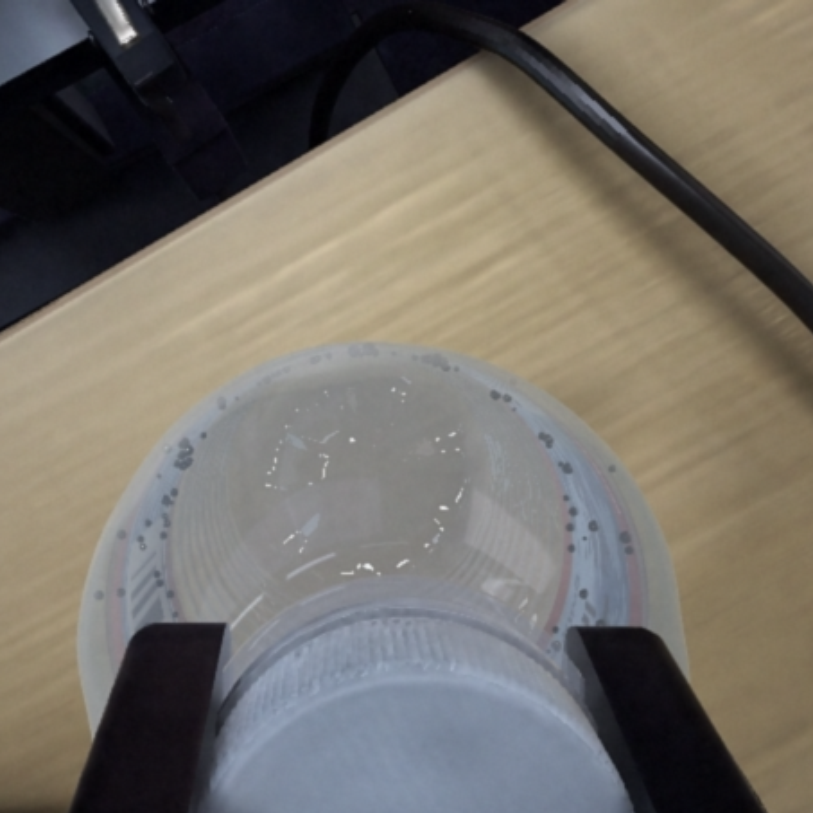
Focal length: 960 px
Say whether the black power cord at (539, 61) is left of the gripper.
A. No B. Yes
A
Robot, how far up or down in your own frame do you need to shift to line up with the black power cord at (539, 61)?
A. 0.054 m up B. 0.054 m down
A
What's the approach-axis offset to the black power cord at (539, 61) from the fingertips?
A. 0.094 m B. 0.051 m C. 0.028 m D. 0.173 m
D
